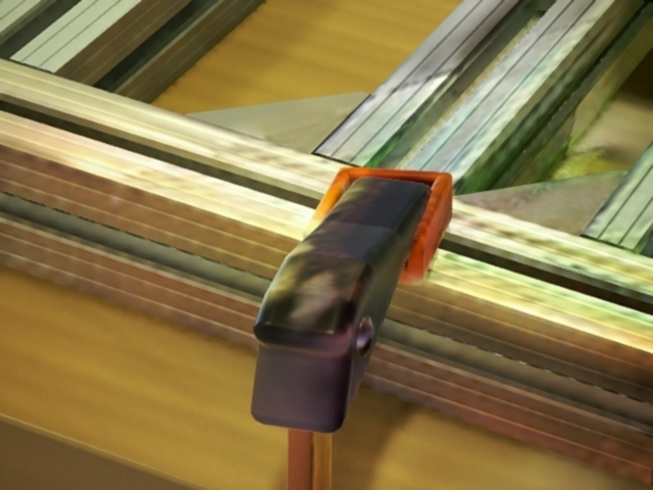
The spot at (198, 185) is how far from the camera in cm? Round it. roughly 65 centimetres
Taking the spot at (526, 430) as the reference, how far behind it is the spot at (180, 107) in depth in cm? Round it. roughly 13 centimetres
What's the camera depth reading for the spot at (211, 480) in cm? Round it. roughly 61 centimetres
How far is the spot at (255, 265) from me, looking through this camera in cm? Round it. roughly 64 centimetres
